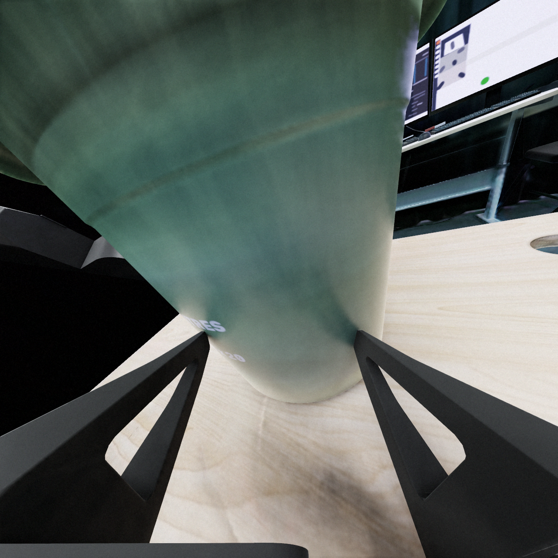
- Which sits further from the lens, the point at column 124, row 332 or the point at column 318, row 511?
- The point at column 124, row 332.
- distance from the point at column 256, row 345 to the point at column 15, row 45?
- 110 millimetres.
- How far does the camera sit from the point at column 270, row 502?
- 102 millimetres.
- What's the camera depth reading for the point at column 256, row 345?
- 94 millimetres.
- Depth estimate for the point at column 15, row 45, please.
- 34 millimetres.
- Along the viewing direction, how far away is the point at column 488, row 389?
- 110 millimetres.
- how far away is the point at column 236, row 329 from the camera in this shot
- 87 millimetres.
